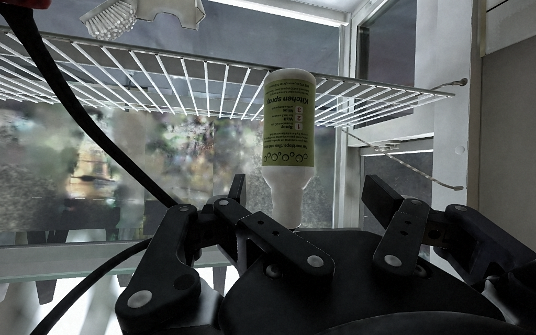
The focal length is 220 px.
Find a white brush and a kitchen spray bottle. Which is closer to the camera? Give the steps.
White brush: at (93, 21), depth ≈ 32.0 cm
Kitchen spray bottle: at (288, 169), depth ≈ 24.2 cm
Comparison: 24.2 < 32.0
Closer: kitchen spray bottle
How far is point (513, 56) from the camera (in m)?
0.28
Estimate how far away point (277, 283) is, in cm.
6.9
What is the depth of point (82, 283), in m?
0.09
